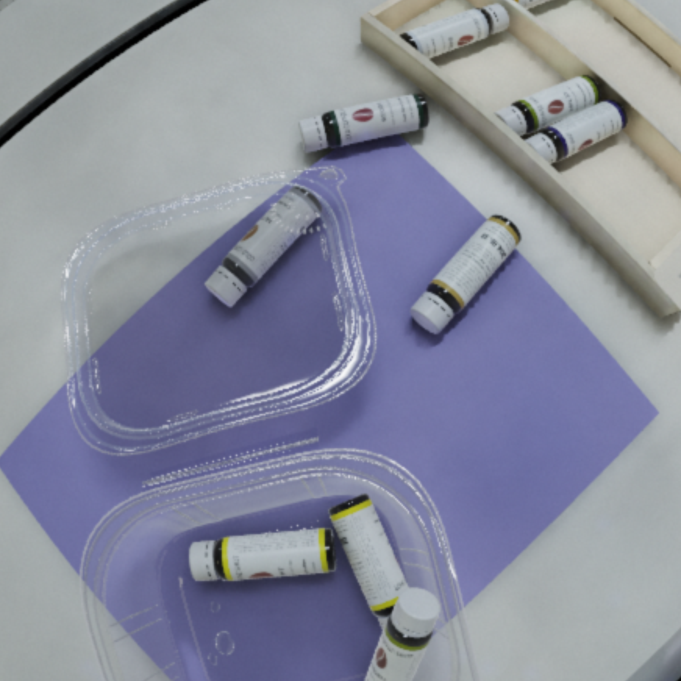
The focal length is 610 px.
* **depth at pixel (302, 2):** 41.8 centimeters
* **proximity winner the bottle at (388, 670) vs pixel (666, 449):** The bottle at (388, 670)
* **depth to pixel (433, 603):** 26.3 centimeters
* **depth reading for pixel (92, 3):** 43.0 centimeters
* **pixel (481, 77) depth from viewpoint:** 39.4 centimeters
